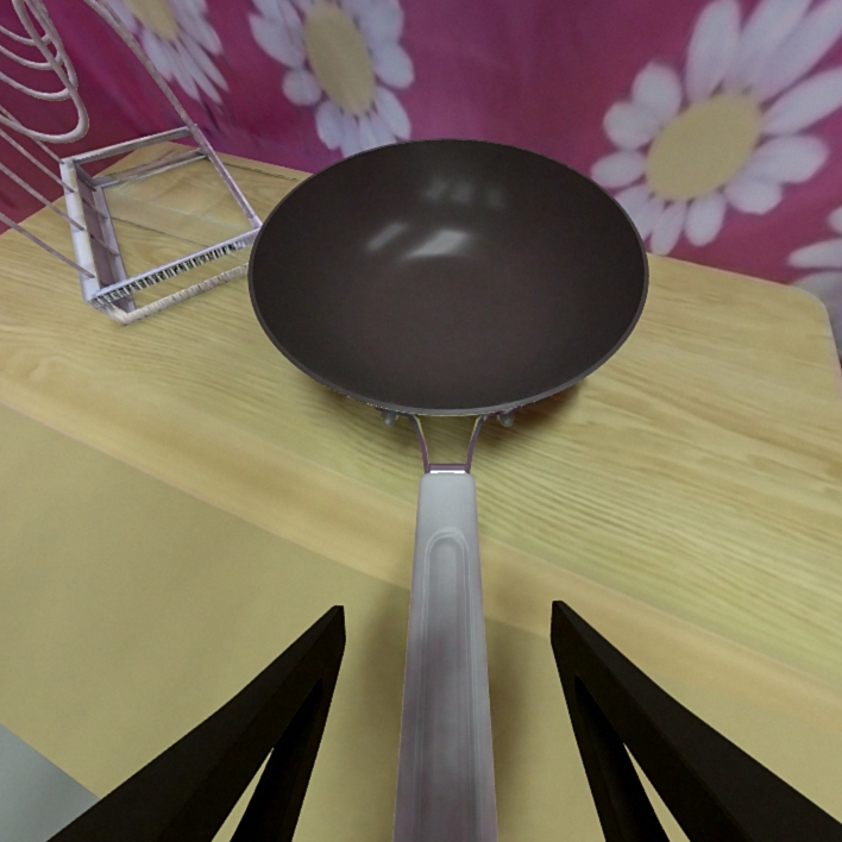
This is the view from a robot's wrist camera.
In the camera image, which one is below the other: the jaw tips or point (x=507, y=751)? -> Point (x=507, y=751)
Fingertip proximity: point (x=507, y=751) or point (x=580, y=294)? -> Point (x=507, y=751)
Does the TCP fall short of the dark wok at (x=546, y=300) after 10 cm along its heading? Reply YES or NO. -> YES
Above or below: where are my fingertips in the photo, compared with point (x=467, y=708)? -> Above
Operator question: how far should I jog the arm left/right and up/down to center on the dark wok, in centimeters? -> 10.7 cm to the right, then 13.9 cm up
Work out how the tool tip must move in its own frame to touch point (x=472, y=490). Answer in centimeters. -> 1.3 cm to the right, then 1.2 cm up, then 5.7 cm forward
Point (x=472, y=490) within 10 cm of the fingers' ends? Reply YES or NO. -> YES
